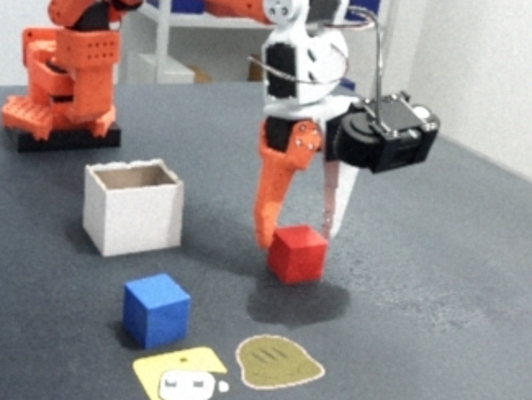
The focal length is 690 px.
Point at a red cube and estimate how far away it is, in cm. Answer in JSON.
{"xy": [300, 261], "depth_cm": 48.7}
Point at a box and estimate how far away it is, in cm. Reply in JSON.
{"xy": [133, 215], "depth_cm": 49.2}
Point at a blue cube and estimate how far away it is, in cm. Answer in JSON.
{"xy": [156, 315], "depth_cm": 39.7}
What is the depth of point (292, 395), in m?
0.38
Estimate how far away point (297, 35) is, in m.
0.44
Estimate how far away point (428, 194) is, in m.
0.68
